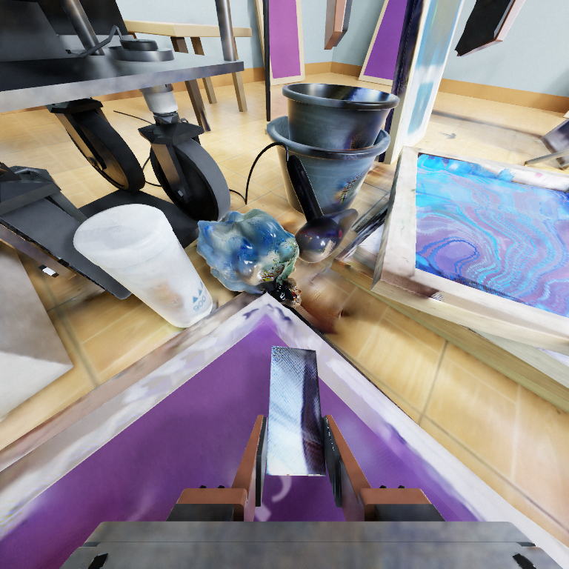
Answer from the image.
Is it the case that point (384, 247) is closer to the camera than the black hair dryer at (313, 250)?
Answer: Yes
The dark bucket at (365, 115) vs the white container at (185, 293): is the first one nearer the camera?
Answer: No
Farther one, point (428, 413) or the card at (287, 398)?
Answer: Point (428, 413)
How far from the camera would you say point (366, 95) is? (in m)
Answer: 0.452 metres
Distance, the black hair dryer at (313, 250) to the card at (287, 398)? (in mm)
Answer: 289 millimetres
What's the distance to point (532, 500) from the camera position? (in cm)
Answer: 23.0 centimetres
